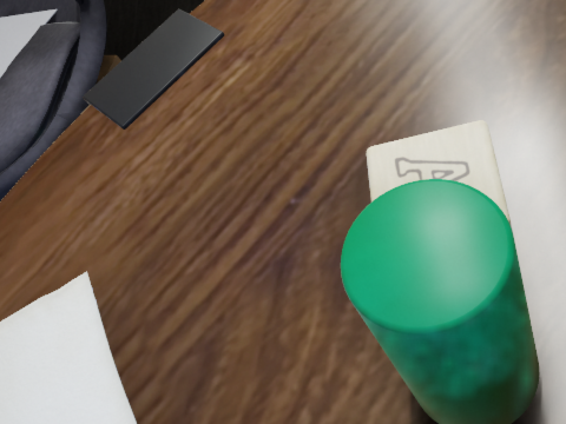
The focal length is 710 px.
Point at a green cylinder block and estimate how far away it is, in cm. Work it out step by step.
Location: (442, 271)
Opposite edges: (364, 322), (524, 290)
Size in the image = √((524 - 364)² + (322 - 290)²) = 163 px
Actual size ≈ 2.8 cm
Depth = focal length · actual size / size in the image = 710 · 2.8 / 163 = 12.2 cm
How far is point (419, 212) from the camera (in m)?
0.122
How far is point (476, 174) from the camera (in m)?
0.158
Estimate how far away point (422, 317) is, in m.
0.111
